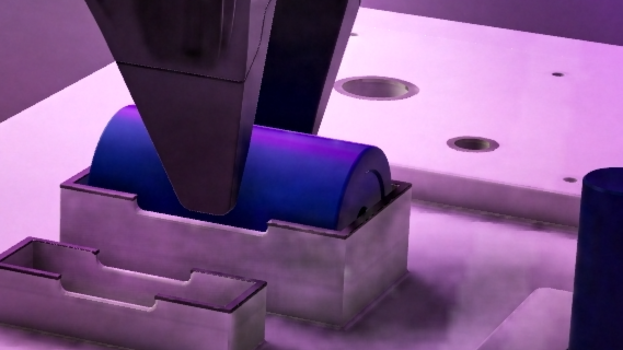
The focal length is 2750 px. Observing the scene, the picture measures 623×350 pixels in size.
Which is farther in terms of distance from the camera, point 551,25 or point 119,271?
point 551,25

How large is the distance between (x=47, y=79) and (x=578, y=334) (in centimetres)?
26.9

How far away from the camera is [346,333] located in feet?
1.852

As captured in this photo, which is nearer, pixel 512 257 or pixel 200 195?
pixel 200 195

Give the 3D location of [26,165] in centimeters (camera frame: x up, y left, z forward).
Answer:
(0.2, 6.8, 65.8)

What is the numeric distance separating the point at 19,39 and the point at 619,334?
1.031 ft

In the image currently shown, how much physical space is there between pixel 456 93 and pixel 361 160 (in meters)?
0.133

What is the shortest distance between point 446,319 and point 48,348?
0.084 m

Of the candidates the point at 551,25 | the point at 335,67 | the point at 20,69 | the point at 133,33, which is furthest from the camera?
the point at 551,25

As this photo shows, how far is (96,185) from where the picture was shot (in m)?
0.584

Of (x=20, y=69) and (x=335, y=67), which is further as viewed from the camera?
(x=20, y=69)

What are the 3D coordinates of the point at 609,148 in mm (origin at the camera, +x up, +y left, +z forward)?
(6, -72, 662)

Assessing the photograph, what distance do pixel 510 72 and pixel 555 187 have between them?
0.093 meters

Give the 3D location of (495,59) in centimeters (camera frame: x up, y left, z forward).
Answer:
(3.1, -4.9, 73.2)

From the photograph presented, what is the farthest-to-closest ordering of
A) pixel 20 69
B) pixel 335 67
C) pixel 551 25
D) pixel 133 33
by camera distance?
pixel 551 25
pixel 20 69
pixel 335 67
pixel 133 33

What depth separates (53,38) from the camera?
78.7 cm

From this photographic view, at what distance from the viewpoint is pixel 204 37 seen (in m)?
0.545

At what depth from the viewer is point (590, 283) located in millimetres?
511

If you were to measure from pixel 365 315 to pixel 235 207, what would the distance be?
0.035 metres

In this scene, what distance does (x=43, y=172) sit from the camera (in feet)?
2.145

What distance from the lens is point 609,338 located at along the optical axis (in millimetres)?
513

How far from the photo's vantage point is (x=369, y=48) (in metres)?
0.736

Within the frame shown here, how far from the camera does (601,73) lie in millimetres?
723
